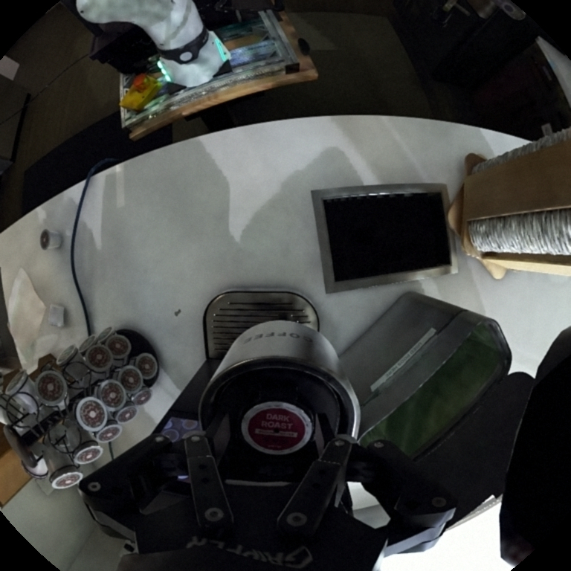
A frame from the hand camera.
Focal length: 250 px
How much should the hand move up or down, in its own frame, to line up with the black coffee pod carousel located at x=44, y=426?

down by 0.101 m

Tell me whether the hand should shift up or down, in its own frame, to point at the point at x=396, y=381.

down

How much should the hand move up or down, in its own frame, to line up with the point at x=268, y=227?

up by 0.209 m

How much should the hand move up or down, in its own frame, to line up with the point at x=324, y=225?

up by 0.212 m

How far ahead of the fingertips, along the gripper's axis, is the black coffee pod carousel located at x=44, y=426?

0.044 m

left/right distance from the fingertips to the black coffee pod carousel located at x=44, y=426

left by 0.325 m

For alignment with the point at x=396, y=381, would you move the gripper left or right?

right

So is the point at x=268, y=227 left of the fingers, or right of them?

left

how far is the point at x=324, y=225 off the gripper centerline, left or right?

right by 0.078 m

